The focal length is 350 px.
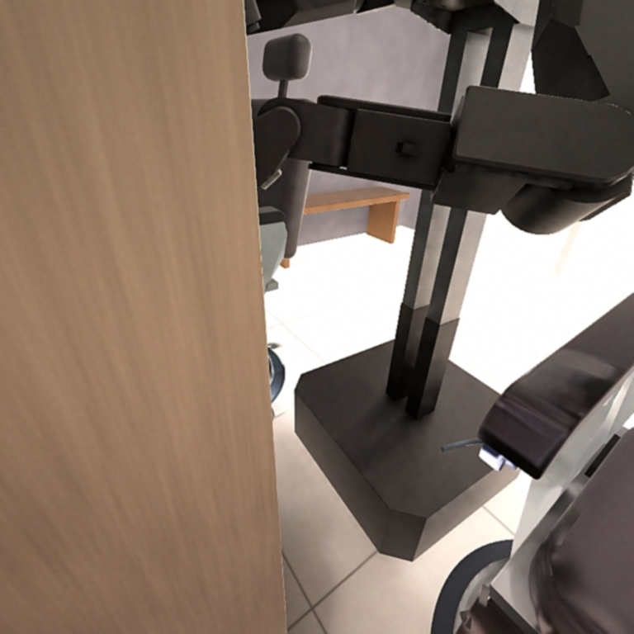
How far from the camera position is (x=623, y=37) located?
0.35m

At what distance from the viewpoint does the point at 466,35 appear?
66.8 centimetres

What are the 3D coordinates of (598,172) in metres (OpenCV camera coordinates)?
(0.256, -0.131, 0.315)

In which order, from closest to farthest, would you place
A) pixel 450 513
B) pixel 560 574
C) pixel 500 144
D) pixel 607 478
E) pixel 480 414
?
pixel 500 144 → pixel 560 574 → pixel 607 478 → pixel 450 513 → pixel 480 414

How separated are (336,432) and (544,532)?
57.4cm

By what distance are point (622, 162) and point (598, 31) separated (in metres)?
0.15

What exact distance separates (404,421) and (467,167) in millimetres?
888

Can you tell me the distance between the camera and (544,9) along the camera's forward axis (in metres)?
0.41

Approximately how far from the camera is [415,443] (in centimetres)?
100.9

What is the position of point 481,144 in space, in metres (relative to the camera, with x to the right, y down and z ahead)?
(0.156, -0.164, 0.330)

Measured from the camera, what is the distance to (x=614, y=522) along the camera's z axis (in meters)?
0.47

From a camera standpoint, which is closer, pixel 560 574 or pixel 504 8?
pixel 560 574

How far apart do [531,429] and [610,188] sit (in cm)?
25.3

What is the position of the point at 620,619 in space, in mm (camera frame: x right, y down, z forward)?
(329, 328, 377)

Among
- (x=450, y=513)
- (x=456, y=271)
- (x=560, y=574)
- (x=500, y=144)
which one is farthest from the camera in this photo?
(x=450, y=513)

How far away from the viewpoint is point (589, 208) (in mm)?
344

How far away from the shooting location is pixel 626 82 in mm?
343

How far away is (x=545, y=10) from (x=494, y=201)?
0.24 metres

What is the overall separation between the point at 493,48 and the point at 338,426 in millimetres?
960

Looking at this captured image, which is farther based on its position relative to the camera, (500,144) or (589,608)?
(589,608)

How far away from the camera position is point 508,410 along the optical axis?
0.39m

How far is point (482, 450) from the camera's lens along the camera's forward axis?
705 mm

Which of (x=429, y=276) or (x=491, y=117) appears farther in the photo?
(x=429, y=276)
